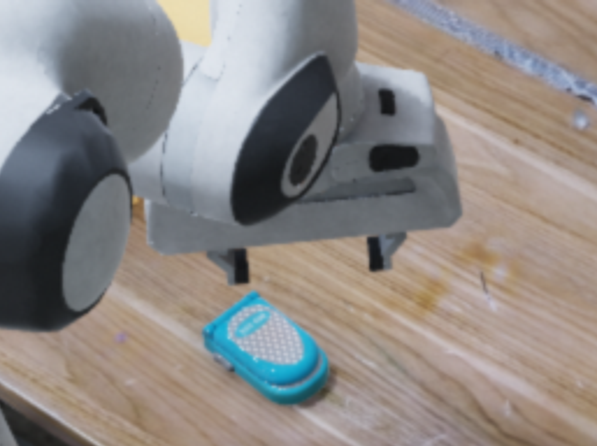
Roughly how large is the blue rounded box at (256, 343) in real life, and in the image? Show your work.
Actual span ~ 9.0 cm
Edge pixels: (220, 315), (317, 391)
Span in the image = sqrt((317 - 220)**2 + (391 - 315)**2) = 123 px
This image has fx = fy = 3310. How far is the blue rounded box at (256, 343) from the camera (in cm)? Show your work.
Distance from the camera = focal length * actual span / span in the image = 3310 * 9.0 / 123 = 242.2 cm
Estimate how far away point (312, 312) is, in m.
2.37
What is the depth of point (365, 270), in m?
2.39
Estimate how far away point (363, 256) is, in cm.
240.2
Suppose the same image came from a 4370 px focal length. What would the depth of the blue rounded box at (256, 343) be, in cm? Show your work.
Distance from the camera = focal length * actual span / span in the image = 4370 * 9.0 / 123 = 319.8 cm
